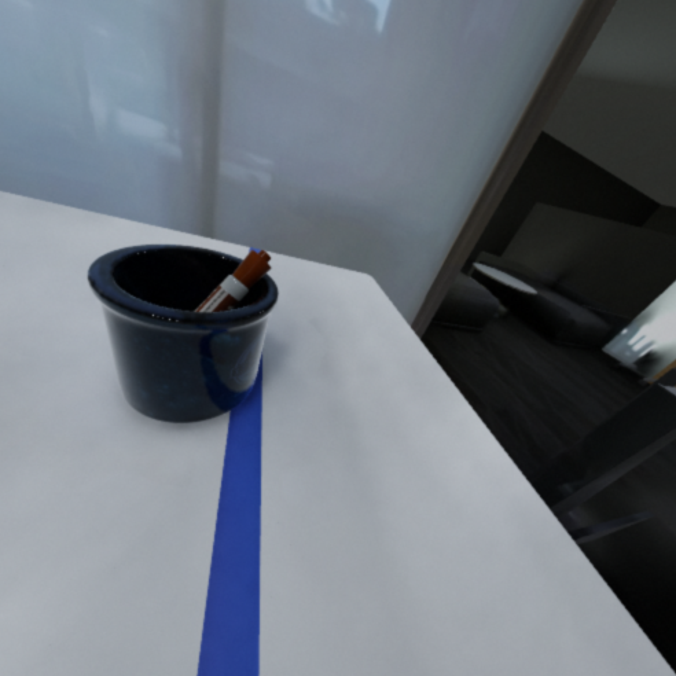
So how far away from us is point (291, 482) in this picture?
A: 0.18m
B: 0.26m
C: 0.12m
D: 0.08m
Answer:
A
So how far away from us is point (407, 569) in this picture?
A: 0.16m
B: 0.04m
C: 0.10m
D: 0.06m
Answer:
A
So how far away from us is point (345, 487) in this picture?
A: 0.33m
B: 0.18m
Answer:
B
So how far away from us is point (80, 500) in this picture?
A: 0.88m
B: 0.25m
C: 0.47m
D: 0.14m
Answer:
D
So how far away from us is point (70, 238) in this picture?
A: 0.18m
B: 0.10m
C: 0.33m
Answer:
C
So how far away from us is point (363, 661) in this picture?
A: 0.08m
B: 0.12m
Answer:
B
the camera and point (206, 283) more than 0.5m apart?
A: No
B: Yes
Answer:
A
How far is point (70, 238) located from point (345, 487)?
A: 0.94m
B: 0.44m
Answer:
B
